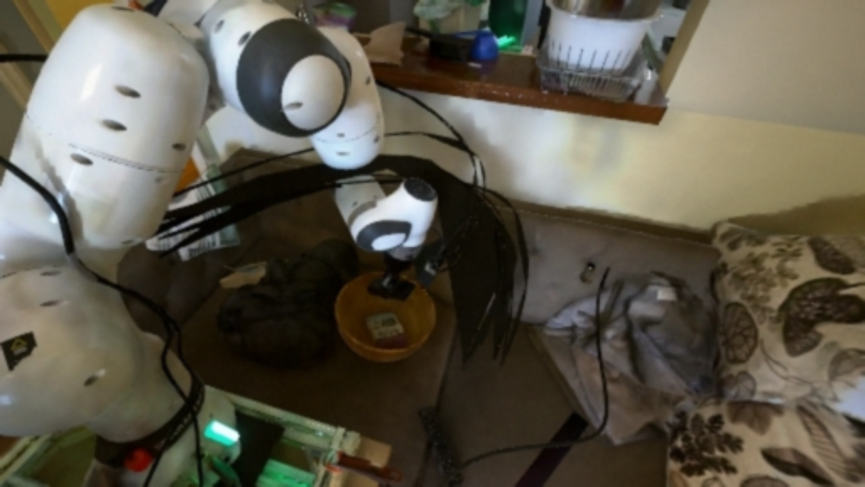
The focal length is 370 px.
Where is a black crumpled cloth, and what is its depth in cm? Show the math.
Position in the image: (271, 318)
Opposite edges: (264, 365), (301, 255)
Size in the image = sqrt((301 - 264)^2 + (365 - 255)^2) = 116 px
Physical size: about 31.7 cm
Depth = focal length * physical size / size in the image = 370 * 31.7 / 116 = 101.1 cm
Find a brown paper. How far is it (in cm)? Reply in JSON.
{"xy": [391, 44], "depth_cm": 104.5}
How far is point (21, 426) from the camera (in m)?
0.288
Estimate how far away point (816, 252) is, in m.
0.813
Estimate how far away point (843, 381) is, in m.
0.680
